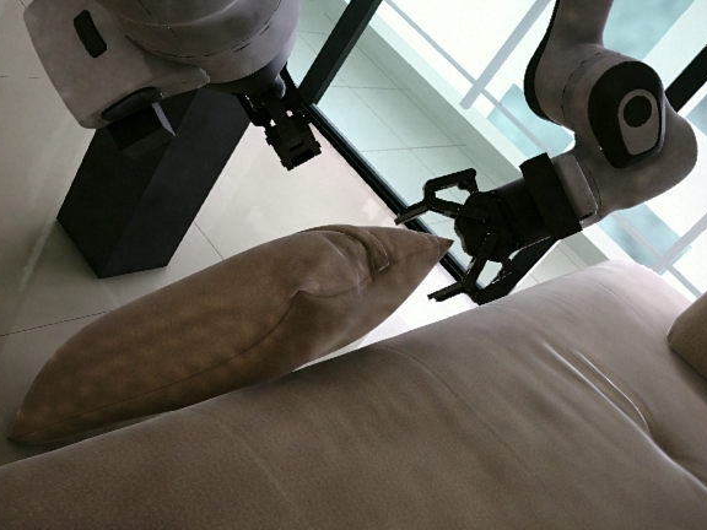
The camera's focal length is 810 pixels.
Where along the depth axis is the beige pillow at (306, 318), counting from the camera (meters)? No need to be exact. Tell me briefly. It's about 0.70 metres away.
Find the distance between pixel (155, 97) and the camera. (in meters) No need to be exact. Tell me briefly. Somewhere near 0.38 metres.
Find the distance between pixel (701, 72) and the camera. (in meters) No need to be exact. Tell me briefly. 1.55 metres or so.
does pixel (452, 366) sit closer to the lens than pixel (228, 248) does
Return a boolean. true
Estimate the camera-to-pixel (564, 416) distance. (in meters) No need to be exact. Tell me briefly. Around 0.95 metres.
